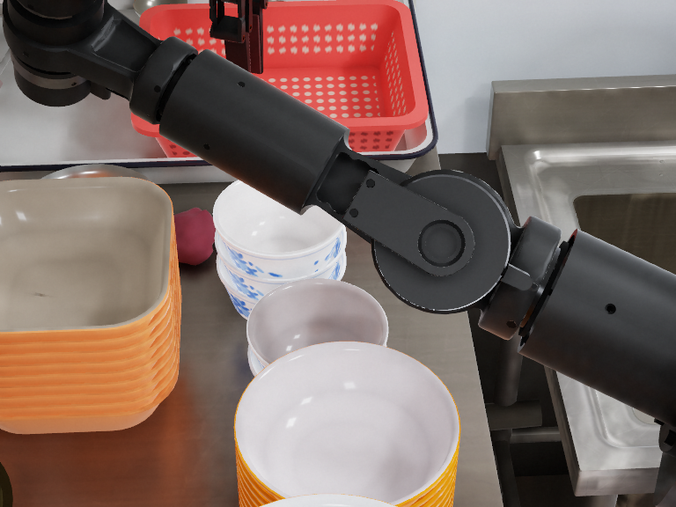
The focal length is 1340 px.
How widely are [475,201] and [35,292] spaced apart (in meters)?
0.405

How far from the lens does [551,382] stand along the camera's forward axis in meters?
1.546

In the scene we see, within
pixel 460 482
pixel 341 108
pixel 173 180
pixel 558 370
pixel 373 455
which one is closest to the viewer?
pixel 558 370

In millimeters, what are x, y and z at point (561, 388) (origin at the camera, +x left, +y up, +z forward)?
(-250, -152, 1503)

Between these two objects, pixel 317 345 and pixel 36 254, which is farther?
pixel 36 254

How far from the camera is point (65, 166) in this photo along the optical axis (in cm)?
127.6

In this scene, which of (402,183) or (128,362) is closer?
(402,183)

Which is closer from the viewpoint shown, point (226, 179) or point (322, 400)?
point (322, 400)

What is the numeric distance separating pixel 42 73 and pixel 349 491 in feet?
1.269

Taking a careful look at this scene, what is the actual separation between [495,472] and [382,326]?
0.147m

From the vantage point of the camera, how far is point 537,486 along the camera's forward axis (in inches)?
93.90

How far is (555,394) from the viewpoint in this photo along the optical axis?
60.01 inches

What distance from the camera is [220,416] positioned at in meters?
1.104

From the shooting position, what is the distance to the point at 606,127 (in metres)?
1.823

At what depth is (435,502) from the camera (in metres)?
0.914

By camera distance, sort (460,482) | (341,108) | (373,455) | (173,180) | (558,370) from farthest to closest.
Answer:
(341,108)
(173,180)
(460,482)
(373,455)
(558,370)

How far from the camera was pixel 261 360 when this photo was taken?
1030mm

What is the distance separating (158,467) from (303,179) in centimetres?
27.5

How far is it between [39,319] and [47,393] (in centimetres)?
6.3

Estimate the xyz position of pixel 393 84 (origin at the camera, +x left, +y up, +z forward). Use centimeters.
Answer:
(-5.8, 17.6, 139.5)

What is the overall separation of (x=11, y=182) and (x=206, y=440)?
0.262 m

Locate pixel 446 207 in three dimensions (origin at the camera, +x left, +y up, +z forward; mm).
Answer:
(-68, 29, 837)

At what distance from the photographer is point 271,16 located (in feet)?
4.724
